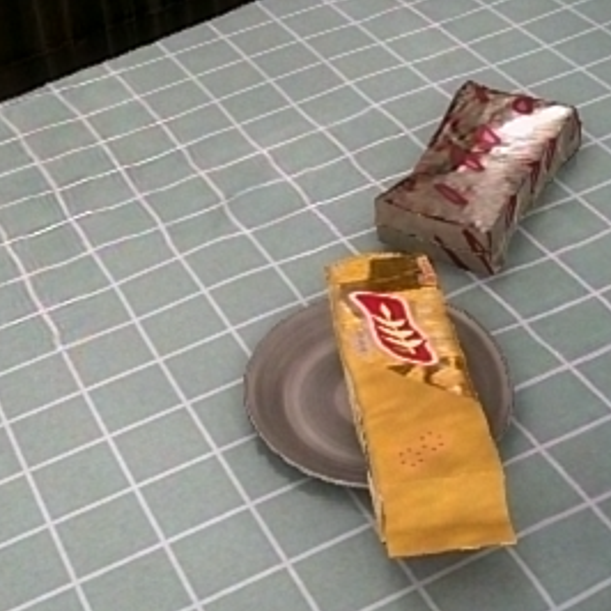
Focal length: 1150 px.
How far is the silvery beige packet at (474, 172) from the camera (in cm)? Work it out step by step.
Real span ≈ 7.6 cm
Edges: (428, 142), (530, 208)
Span in the image = sqrt((530 - 428)^2 + (208 - 142)^2) = 121 px
Depth = focal length * real span / span in the image = 1150 * 7.6 / 121 = 72.2 cm
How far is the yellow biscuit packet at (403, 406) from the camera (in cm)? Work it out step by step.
Real span ≈ 6.1 cm
Edges: (353, 418), (474, 390)
Span in the image = sqrt((474 - 353)^2 + (418 - 390)^2) = 124 px
Depth = focal length * real span / span in the image = 1150 * 6.1 / 124 = 56.6 cm
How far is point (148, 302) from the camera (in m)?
0.70
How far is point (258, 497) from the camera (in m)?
0.58
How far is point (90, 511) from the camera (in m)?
0.59
